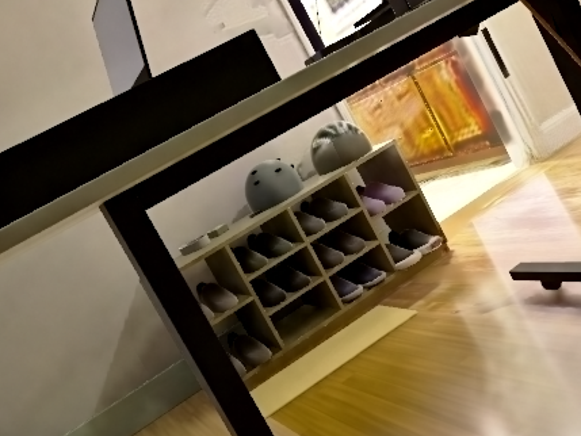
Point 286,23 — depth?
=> About 2.71 m
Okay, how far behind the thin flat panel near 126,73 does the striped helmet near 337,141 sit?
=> About 1.18 m
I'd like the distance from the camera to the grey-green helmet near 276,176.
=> About 2.38 m
